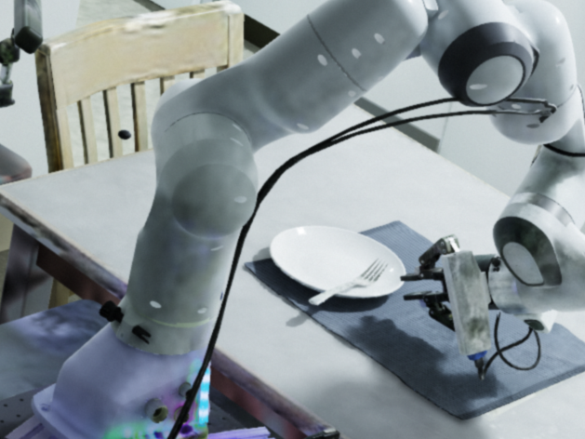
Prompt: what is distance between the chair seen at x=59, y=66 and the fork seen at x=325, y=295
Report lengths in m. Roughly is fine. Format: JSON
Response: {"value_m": 0.6}

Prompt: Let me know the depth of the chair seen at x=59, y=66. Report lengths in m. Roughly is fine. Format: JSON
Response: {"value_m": 3.3}

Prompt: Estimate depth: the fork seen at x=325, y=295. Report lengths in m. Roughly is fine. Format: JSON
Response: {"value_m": 3.0}

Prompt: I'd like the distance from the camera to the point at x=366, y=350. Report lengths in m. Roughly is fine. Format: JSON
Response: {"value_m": 2.9}

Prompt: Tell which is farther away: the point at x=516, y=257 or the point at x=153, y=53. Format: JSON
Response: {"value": "point at x=153, y=53"}

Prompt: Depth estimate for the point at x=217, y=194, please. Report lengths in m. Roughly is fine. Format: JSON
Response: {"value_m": 2.3}

